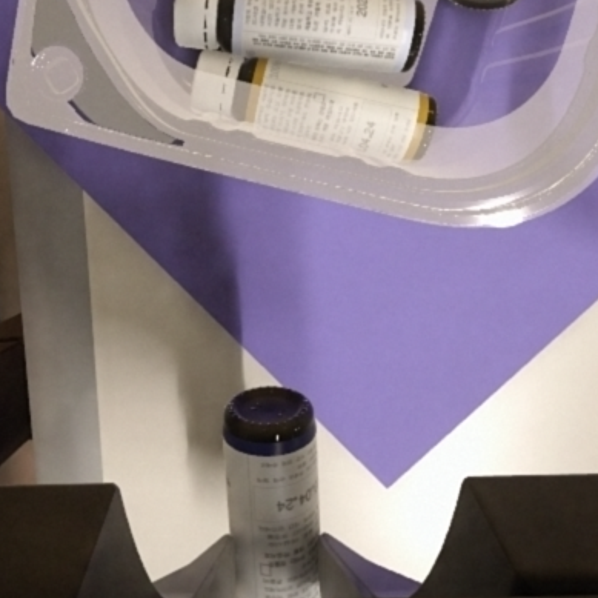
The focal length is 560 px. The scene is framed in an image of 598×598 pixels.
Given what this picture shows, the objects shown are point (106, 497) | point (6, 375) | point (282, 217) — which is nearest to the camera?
point (106, 497)

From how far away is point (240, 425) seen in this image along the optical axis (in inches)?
5.43

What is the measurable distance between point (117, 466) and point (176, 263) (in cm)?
8.3

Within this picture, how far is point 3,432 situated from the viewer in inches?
17.06

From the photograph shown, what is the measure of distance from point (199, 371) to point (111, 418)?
39 mm

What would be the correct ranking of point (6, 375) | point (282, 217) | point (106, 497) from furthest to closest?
point (6, 375) > point (282, 217) > point (106, 497)

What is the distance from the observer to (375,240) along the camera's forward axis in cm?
20.7

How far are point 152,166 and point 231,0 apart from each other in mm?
64

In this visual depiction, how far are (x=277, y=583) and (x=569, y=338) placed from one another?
5.52 inches

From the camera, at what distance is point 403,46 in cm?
17.1

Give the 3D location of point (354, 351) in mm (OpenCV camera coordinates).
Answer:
(20, 19, 215)

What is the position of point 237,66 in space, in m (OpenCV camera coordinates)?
(-0.020, -0.074, 0.170)

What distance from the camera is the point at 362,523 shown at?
23.1 centimetres

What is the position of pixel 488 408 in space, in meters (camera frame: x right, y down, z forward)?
(0.070, 0.040, 0.225)

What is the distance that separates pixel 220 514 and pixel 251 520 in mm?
91

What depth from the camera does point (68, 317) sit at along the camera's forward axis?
0.21 meters

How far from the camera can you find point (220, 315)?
8.24 inches

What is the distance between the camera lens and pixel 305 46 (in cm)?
17.1

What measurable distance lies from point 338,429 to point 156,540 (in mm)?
85

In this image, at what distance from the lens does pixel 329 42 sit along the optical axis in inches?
6.67

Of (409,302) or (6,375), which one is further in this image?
(6,375)

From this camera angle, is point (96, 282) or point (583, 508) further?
point (96, 282)
